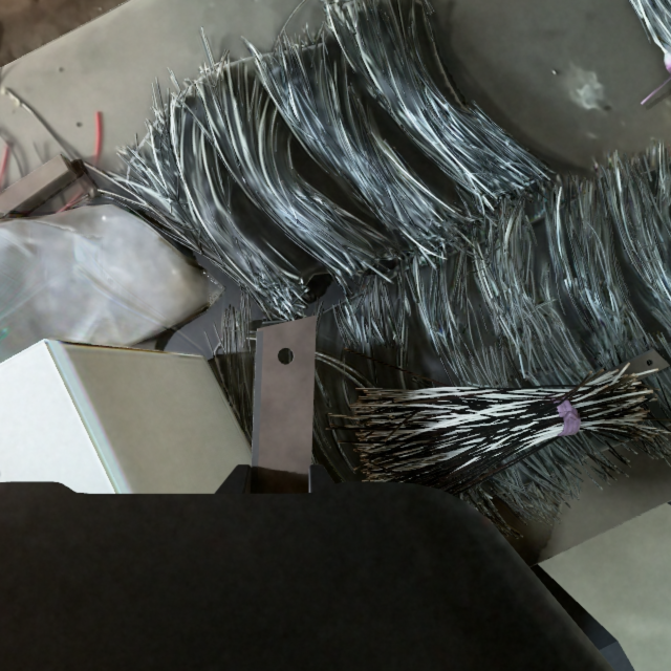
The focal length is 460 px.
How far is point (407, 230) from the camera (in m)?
0.40
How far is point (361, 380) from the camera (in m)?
0.41
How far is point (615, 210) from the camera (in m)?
0.40
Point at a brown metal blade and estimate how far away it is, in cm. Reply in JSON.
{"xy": [274, 404], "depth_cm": 13.9}
